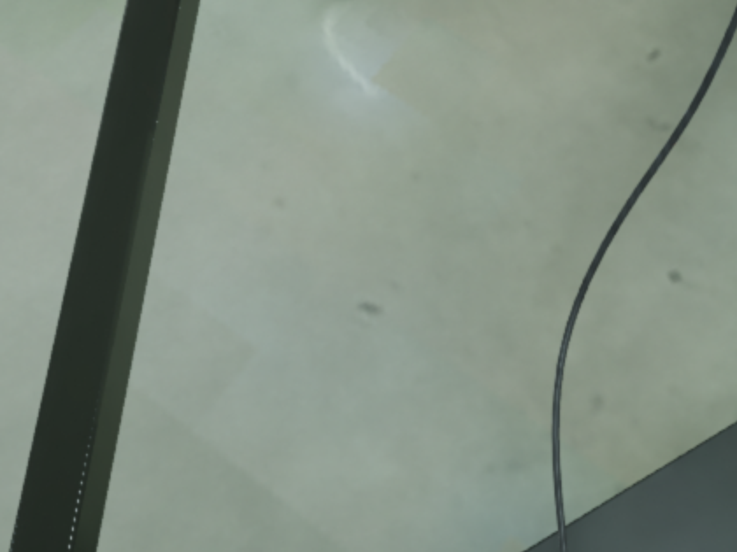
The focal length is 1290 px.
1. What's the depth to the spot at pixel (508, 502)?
1.5 metres
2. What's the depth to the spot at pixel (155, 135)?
0.5 metres
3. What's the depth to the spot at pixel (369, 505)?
1.5 metres
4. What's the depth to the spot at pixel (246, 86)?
1.8 metres
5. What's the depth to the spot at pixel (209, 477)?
1.6 metres
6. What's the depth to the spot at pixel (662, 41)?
1.7 metres
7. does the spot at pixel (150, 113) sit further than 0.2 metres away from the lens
Yes
